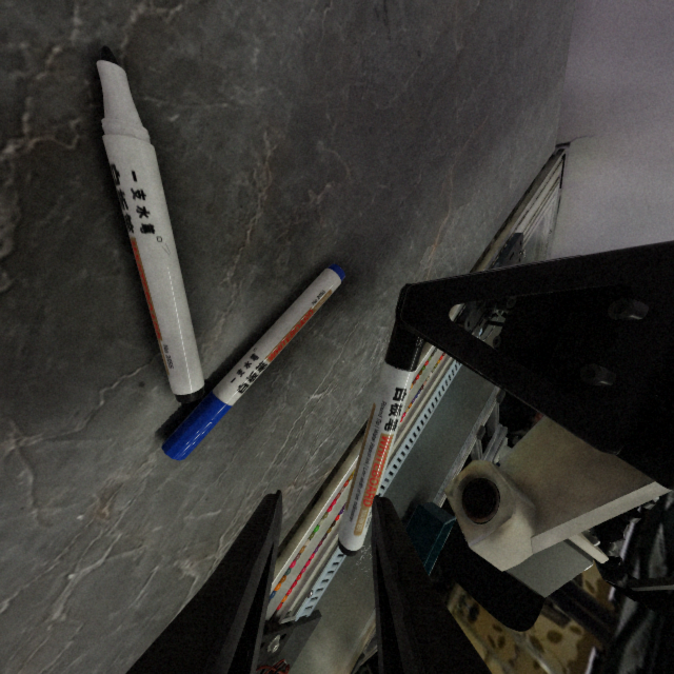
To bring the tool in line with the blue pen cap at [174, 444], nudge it left.
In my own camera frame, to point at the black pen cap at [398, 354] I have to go up.
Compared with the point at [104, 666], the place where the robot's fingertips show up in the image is higher.
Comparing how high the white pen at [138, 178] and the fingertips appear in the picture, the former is higher.
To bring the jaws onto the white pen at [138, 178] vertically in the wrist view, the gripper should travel 112 millimetres up.
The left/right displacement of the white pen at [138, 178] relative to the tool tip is 63 millimetres left.
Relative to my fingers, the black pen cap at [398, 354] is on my right.
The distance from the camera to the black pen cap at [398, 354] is 96 millimetres.
